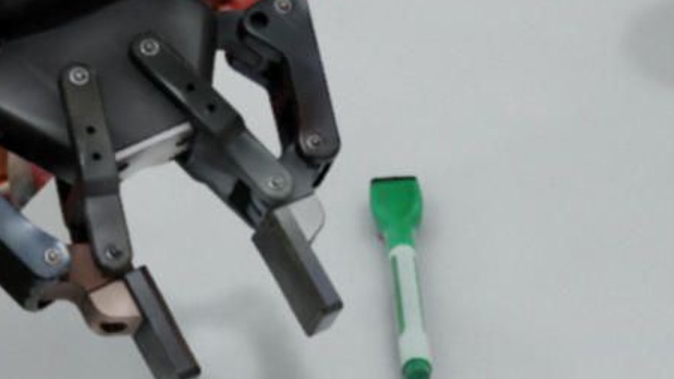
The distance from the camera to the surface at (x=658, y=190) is 1134 millimetres.
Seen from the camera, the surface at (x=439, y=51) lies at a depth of 1237 millimetres.
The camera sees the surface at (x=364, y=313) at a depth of 1087 millimetres.
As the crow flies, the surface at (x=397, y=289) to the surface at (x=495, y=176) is 94 millimetres.
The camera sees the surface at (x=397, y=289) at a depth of 1080 millimetres.
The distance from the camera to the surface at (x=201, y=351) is 1078 millimetres.
